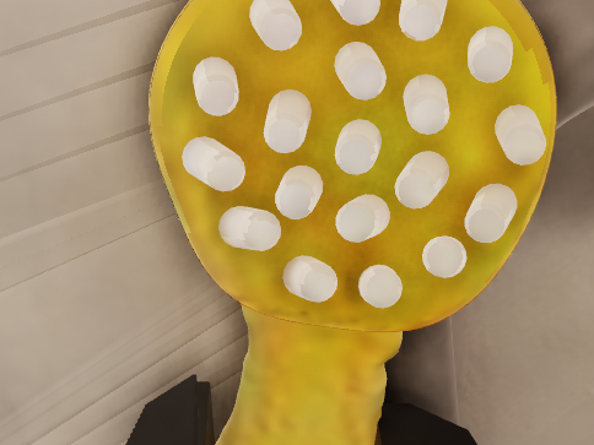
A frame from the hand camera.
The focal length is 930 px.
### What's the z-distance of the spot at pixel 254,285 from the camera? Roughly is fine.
That's 4 inches.

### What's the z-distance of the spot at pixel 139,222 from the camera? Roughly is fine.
That's 4 inches.

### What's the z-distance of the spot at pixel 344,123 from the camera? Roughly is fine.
That's 4 inches.

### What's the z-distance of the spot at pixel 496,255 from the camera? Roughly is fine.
That's 4 inches.

